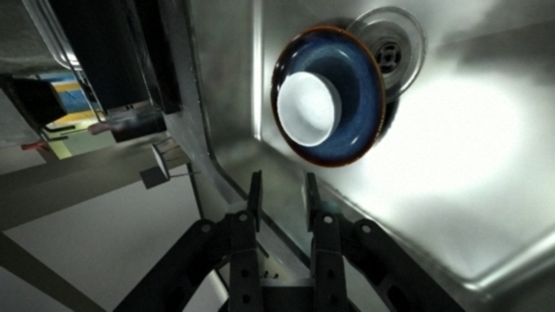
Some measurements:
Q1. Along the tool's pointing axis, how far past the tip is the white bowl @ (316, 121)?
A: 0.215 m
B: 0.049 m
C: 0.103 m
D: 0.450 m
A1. A

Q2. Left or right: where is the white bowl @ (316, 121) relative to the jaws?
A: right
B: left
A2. A

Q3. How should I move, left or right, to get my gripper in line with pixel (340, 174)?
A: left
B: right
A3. B

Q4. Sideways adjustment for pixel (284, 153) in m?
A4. Right: 0.012 m.

